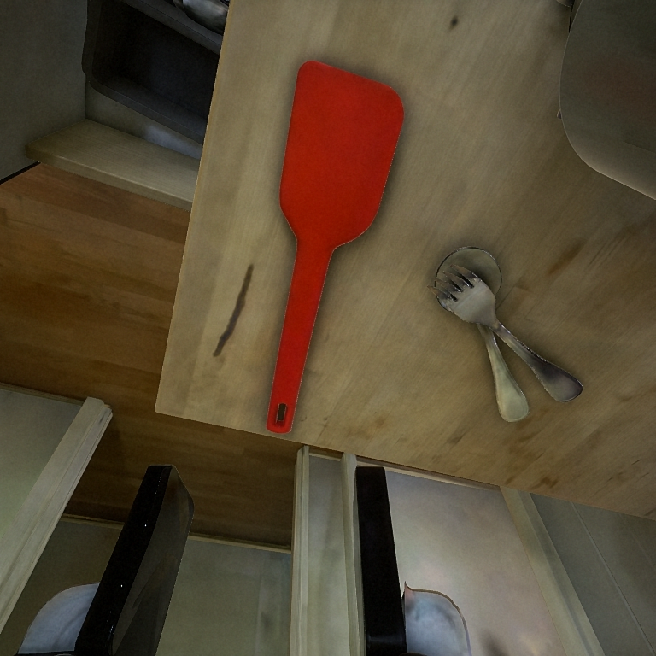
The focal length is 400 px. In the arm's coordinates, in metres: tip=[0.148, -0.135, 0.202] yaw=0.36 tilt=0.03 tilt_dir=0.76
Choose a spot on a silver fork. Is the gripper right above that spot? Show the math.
Silver fork: at (479, 307)
Spot straight below the gripper: (294, 232)
Error right in the image ≈ 0.119 m
Error up in the image ≈ -0.055 m
Image right, in the arm's axes = (cos(yaw), sin(yaw)) = (cos(0.36), sin(0.36)) = (0.936, 0.352)
Image up, in the arm's axes = (-sin(yaw), cos(yaw)) = (-0.352, 0.936)
Move = error right × image right + error up × image up = 0.119 × (0.936, 0.352) + (-0.055) × (-0.352, 0.936) = (0.131, -0.010) m
Target = tip + move = (0.148, -0.135) + (0.131, -0.010) = (0.279, -0.145) m
Length of the move = √(0.131² + (-0.010)²) = 0.131 m
Lined up (within 0.02 m)? 0.131 ≥ 0.02, so no
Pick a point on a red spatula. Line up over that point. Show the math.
Red spatula: at (350, 129)
Spot straight below the gripper: (294, 232)
Error right in the image ≈ 0.030 m
Error up in the image ≈ 0.055 m
Image right, in the arm's axes = (cos(yaw), sin(yaw)) = (cos(0.36), sin(0.36)) = (0.936, 0.352)
Image up, in the arm's axes = (-sin(yaw), cos(yaw)) = (-0.352, 0.936)
Move = error right × image right + error up × image up = 0.030 × (0.936, 0.352) + 0.055 × (-0.352, 0.936) = (0.009, 0.062) m
Target = tip + move = (0.148, -0.135) + (0.009, 0.062) = (0.157, -0.073) m
Length of the move = √(0.009² + 0.062²) = 0.063 m
Lined up already (within 0.02 m)? 0.063 ≥ 0.02, so no
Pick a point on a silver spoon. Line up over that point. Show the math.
Silver spoon: at (505, 394)
Spot straight below the gripper: (294, 232)
Error right in the image ≈ 0.162 m
Error up in the image ≈ -0.143 m
Image right, in the arm's axes = (cos(yaw), sin(yaw)) = (cos(0.36), sin(0.36)) = (0.936, 0.352)
Image up, in the arm's axes = (-sin(yaw), cos(yaw)) = (-0.352, 0.936)
Move = error right × image right + error up × image up = 0.162 × (0.936, 0.352) + (-0.143) × (-0.352, 0.936) = (0.202, -0.077) m
Target = tip + move = (0.148, -0.135) + (0.202, -0.077) = (0.350, -0.212) m
Length of the move = √(0.202² + (-0.077)²) = 0.216 m
Lined up already (within 0.02 m)? 0.216 ≥ 0.02, so no
